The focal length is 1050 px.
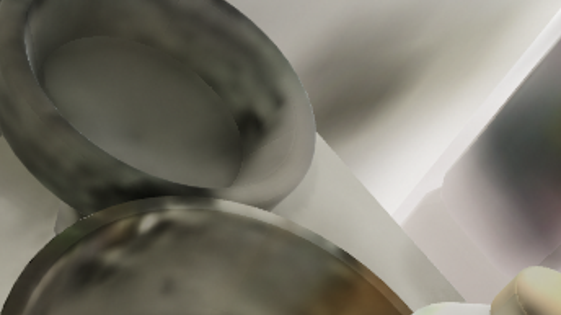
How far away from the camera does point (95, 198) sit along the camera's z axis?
0.594 metres

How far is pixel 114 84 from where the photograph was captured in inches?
27.81

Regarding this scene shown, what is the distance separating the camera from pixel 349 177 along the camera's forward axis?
850 mm

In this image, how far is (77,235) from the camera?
0.535 meters

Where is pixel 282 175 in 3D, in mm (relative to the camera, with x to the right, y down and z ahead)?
(2, 11, 644)

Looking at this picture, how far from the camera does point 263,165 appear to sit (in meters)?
0.678

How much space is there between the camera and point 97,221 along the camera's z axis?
1.796 feet

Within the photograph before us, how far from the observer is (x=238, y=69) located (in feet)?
2.406

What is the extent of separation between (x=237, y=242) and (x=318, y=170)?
0.779ft

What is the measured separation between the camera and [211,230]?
60.1 centimetres

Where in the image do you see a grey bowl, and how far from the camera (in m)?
[188,105], 0.726 m

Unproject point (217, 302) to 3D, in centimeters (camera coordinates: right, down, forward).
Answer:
(-3.7, 8.7, 62.5)

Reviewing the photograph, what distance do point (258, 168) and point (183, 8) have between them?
0.133 metres

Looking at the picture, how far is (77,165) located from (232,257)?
104mm

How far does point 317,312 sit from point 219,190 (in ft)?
0.313
